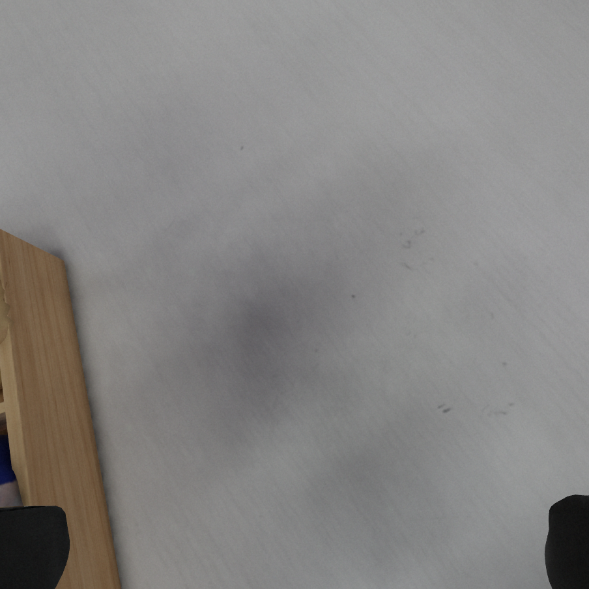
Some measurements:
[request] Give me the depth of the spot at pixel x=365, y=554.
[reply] 18.6 cm
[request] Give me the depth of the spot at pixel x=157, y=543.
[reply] 19.4 cm
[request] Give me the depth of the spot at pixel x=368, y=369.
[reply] 20.2 cm
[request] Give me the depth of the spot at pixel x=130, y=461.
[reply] 20.2 cm
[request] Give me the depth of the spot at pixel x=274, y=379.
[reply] 20.5 cm
